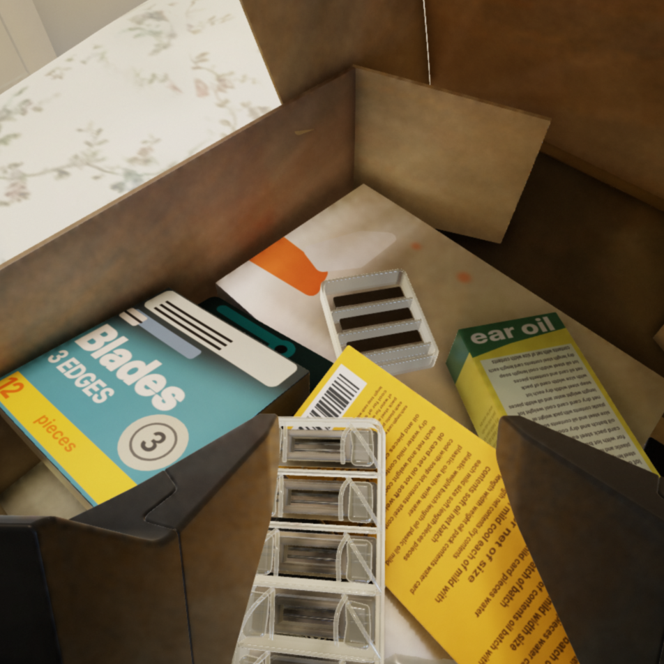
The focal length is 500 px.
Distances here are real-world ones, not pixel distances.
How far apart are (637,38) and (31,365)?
10.54 inches

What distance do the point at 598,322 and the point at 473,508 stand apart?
7.36 inches

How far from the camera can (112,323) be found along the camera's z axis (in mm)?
202

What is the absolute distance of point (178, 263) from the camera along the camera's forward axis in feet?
0.723

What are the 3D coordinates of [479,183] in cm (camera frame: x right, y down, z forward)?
(7.7, -7.8, 26.1)

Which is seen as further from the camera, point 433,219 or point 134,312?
point 433,219

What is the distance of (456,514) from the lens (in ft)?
0.450

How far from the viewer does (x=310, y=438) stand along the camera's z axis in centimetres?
15.0

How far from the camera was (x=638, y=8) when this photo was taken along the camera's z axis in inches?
7.40

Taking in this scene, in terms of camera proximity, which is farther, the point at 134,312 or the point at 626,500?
the point at 134,312

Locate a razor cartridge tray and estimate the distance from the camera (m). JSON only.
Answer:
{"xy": [263, 612], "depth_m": 0.130}

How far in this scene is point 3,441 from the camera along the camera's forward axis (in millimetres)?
199

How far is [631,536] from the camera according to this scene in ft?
0.212

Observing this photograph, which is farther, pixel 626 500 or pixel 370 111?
pixel 370 111

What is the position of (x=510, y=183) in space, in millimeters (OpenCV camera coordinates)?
(90, -75, 252)

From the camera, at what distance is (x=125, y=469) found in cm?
15.2

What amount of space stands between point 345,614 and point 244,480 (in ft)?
0.237

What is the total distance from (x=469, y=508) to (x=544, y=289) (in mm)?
189

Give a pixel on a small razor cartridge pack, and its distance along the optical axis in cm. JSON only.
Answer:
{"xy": [379, 340], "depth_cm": 22.1}
